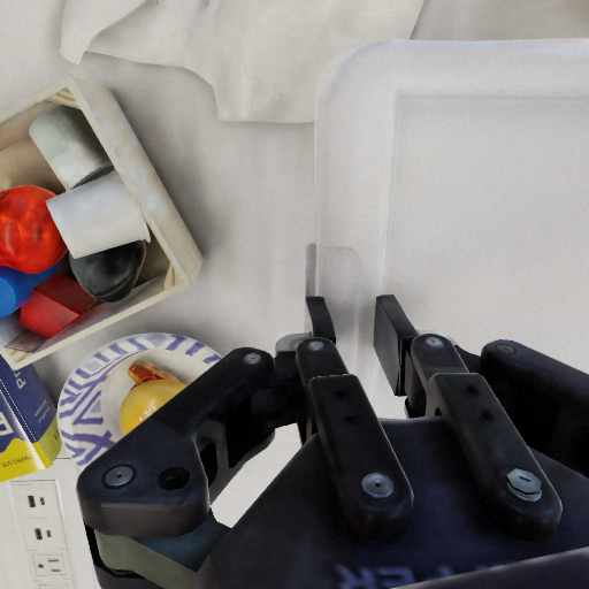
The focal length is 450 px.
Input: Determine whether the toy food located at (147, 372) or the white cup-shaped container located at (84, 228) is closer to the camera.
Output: the white cup-shaped container
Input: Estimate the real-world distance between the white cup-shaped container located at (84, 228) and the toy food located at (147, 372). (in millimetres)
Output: 137 millimetres
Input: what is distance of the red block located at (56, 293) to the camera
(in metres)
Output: 0.309 metres
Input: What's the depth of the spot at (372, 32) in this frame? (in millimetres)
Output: 285 millimetres
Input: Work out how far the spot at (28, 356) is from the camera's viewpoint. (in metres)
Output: 0.291 metres
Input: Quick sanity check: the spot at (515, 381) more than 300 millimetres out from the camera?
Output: nope
